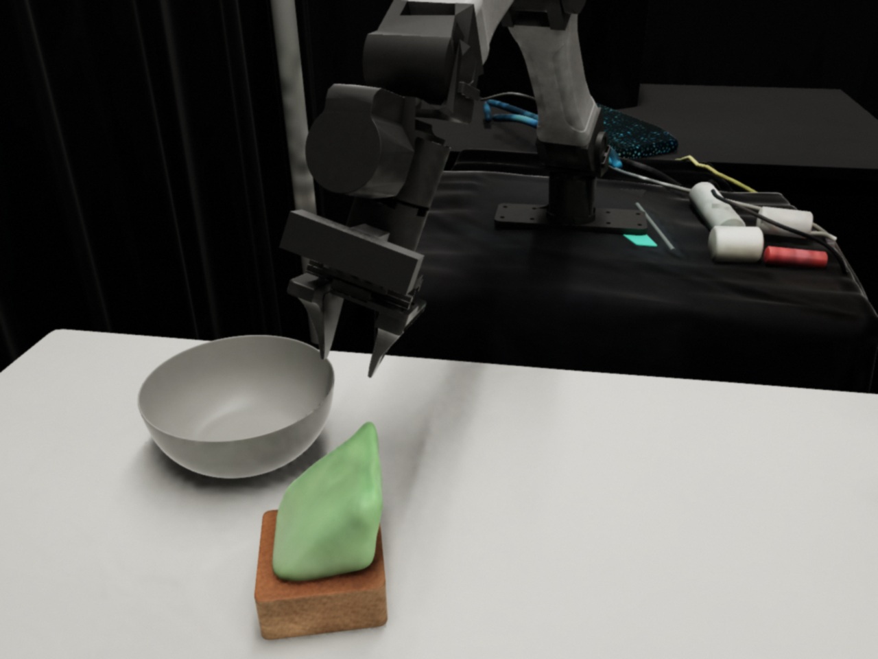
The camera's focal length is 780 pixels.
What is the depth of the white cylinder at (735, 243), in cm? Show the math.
Physical size ≈ 6.5 cm
Edge pixels: (708, 243), (763, 244)
Size in pixels = sqrt((763 - 708)^2 + (244 - 243)^2) = 55 px
Depth = focal length * physical size / size in pixels = 780 * 6.5 / 55 = 92.2 cm
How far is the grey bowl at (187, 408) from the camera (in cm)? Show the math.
Physical size ≈ 16.9 cm
Edge pixels: (146, 425), (334, 388)
Size in pixels = sqrt((334 - 146)^2 + (425 - 388)^2) = 192 px
Depth = focal length * physical size / size in pixels = 780 * 16.9 / 192 = 68.7 cm
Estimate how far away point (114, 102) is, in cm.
137.9
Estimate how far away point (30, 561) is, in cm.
60.4
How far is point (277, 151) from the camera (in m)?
2.108
